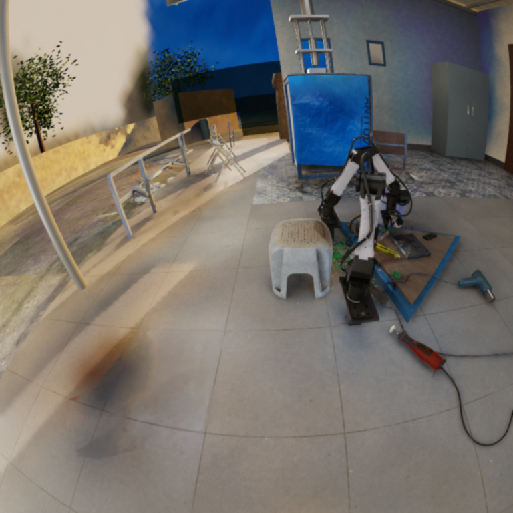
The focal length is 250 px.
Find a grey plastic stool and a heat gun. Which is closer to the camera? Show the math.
Grey plastic stool: at (288, 237), depth ≈ 102.9 cm
Heat gun: at (475, 278), depth ≈ 84.8 cm
Depths: 84.8 < 102.9
Answer: heat gun
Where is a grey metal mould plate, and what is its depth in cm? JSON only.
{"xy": [410, 246], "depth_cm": 109.6}
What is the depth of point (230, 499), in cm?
42.5
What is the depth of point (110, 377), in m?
0.77
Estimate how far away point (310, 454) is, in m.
0.51
